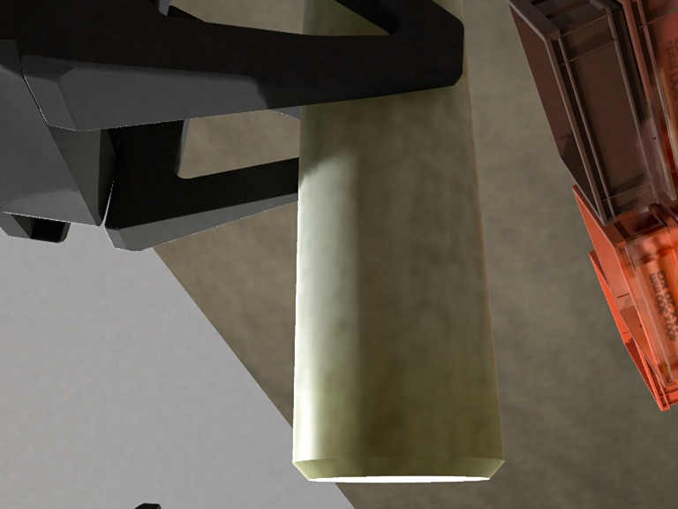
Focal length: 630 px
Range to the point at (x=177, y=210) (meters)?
0.156
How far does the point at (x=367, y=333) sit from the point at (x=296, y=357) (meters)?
0.020
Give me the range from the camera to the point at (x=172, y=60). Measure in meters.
0.101
